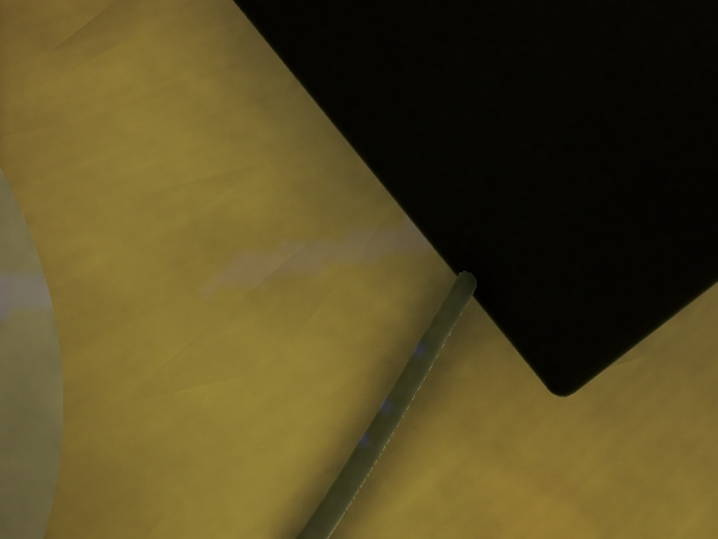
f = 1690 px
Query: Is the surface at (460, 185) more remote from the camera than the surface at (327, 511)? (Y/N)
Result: Y
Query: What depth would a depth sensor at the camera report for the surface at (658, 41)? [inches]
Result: 12.9 inches from the camera.
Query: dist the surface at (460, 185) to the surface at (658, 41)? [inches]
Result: Close to 2.3 inches.
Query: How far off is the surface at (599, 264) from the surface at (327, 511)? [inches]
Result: About 3.4 inches, straight-line.
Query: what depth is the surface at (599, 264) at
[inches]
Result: It's 13.9 inches away.
